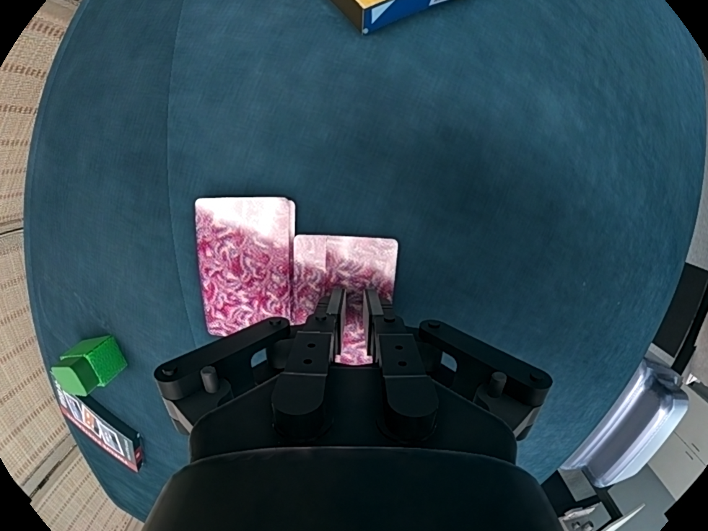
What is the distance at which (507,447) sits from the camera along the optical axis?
0.049m

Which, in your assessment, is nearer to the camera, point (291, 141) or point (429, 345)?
point (429, 345)

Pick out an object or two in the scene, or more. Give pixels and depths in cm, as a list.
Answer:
- green block (81,361): 13.6 cm
- pink card (234,268): 15.2 cm

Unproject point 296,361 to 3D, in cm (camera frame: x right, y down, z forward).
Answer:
(-1.7, 2.8, 7.6)

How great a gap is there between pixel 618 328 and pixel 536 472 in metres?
0.207

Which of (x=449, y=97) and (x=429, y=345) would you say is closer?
(x=429, y=345)

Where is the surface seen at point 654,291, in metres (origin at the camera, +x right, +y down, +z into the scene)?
(0.300, 0.028, 0.162)

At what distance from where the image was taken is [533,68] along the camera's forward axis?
0.121m

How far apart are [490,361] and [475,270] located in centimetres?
8.5

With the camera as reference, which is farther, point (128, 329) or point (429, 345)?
point (128, 329)

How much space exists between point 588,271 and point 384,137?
6.92 inches

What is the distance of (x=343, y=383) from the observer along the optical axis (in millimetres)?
76

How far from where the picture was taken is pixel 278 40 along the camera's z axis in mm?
121

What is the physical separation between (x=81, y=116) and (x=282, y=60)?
18.0 centimetres

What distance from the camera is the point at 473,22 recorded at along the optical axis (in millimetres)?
115

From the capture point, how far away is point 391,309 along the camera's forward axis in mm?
138

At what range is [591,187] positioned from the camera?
0.461 feet

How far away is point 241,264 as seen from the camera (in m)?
0.151
